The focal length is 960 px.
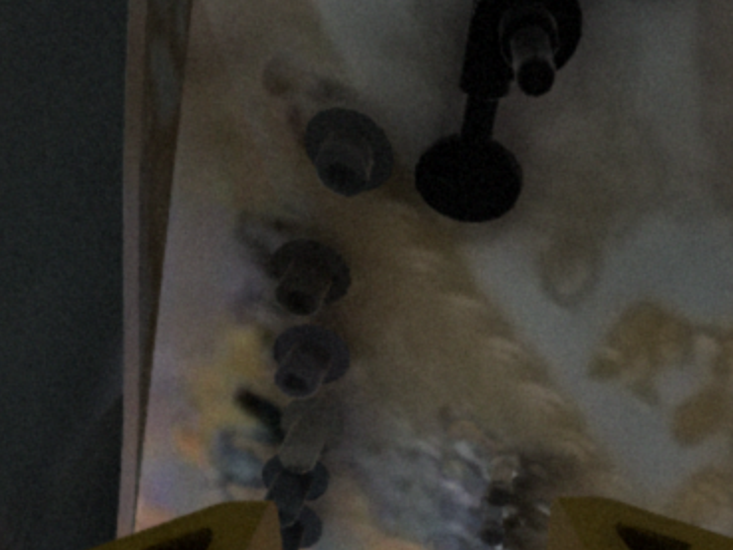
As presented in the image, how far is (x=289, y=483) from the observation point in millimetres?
203

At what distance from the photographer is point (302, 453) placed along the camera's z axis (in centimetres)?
19.2

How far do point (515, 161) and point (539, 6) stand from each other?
3.0 cm

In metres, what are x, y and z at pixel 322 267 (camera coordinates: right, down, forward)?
(-0.008, -0.001, 0.187)

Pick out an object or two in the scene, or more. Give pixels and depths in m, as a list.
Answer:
- black jointed hardware (537,6): 0.153 m

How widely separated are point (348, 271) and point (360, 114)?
3.1 centimetres

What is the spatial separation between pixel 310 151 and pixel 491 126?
0.034 metres

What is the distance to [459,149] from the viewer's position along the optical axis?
0.174 metres

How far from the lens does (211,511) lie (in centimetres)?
8.9

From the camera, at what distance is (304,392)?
7.33 inches

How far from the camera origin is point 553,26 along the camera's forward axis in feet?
0.492

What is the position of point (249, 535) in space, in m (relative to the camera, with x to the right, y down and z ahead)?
(-0.010, 0.023, 0.083)

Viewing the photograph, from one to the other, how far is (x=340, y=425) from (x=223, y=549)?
123mm

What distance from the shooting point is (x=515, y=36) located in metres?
0.148

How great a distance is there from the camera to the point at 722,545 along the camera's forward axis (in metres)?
0.078
